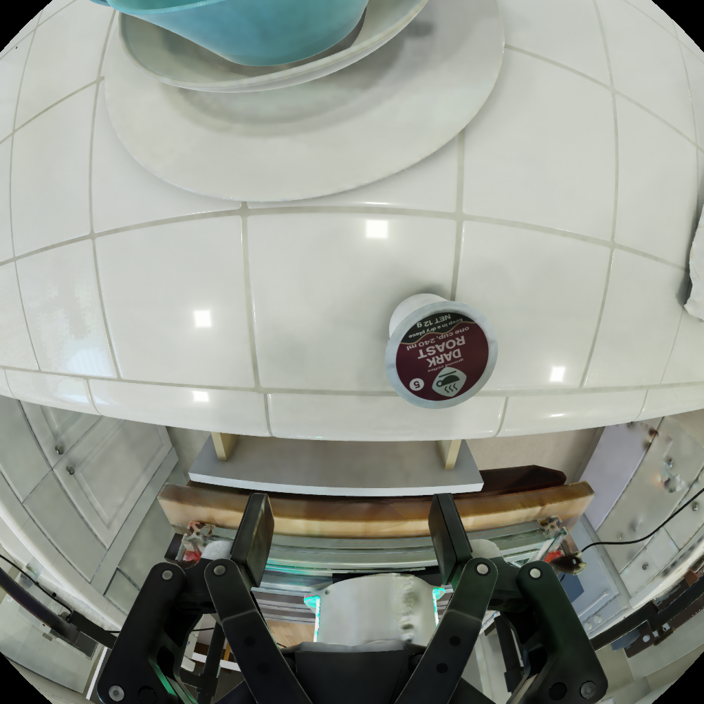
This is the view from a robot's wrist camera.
Project the fingertip-to-point 644,295 vector onto the approach axis: how long is it? Round it. Use a full sentence.
Answer:
In the pointing direction, the distance still to close between the jaws and point 644,295 is 6 cm.
Is the bowl @ 173,58 at a distance of less than 8.7 cm from the tips of the gripper fingers? Write 1 for yes and 0 for no.
Answer:
0
To reach the coffee pod @ 437,348, how far do I go left or right, up or down, forward or back? Round it. Use a full sentence.
Answer:
The displacement from the fingertips to the coffee pod @ 437,348 in the end-effector frame is 3 cm right, 7 cm up and 1 cm forward.
